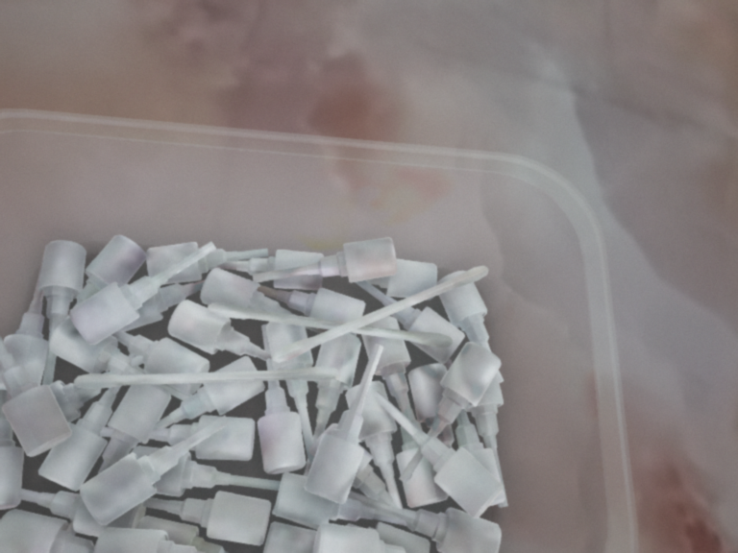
Prompt: I want to know how far the whitish cap located at 243,516 is from the cotton bud located at 362,321. Give it in centimetres. Reply in plain English.
Response: Measured in 3D, the distance from the whitish cap located at 243,516 to the cotton bud located at 362,321 is 6.2 centimetres.

Prompt: Pick the nearer of the surface at 50,349 and the surface at 651,350. Reply in plain English.
Response: When the surface at 50,349 and the surface at 651,350 are compared by distance to the camera, the closer is the surface at 50,349.

Prompt: What depth does the camera see the whitish cap located at 243,516 at in centimetres? Reply in plain English.
Response: In camera coordinates, the whitish cap located at 243,516 has a depth of 17.8 centimetres.

Prompt: What is the distance between the camera and the cotton bud located at 362,321 in centimetres? Reply in plain English.
Response: From the look of it, the cotton bud located at 362,321 is 19.7 centimetres from the camera.

Prompt: Estimate depth: the surface at 337,55. Give it in centimetres. Reply in plain English.
Response: From where the picture was taken, the surface at 337,55 is about 26.1 centimetres away.

Prompt: Report the depth value at the surface at 203,379. Give it in centimetres. Reply in plain English.
Response: The distance between the camera and the surface at 203,379 comes out to 18.8 centimetres.

Prompt: Along the viewing direction, how far away is the surface at 174,28 in centimetres? Reply in plain English.
Response: From the viewpoint of this photo, the surface at 174,28 is 25.8 centimetres away.

Prompt: how far away is the surface at 151,323 from the camera in this shot
Give it in centimetres. Reply in plain English.
Response: From the viewpoint of this photo, the surface at 151,323 is 20.3 centimetres away.

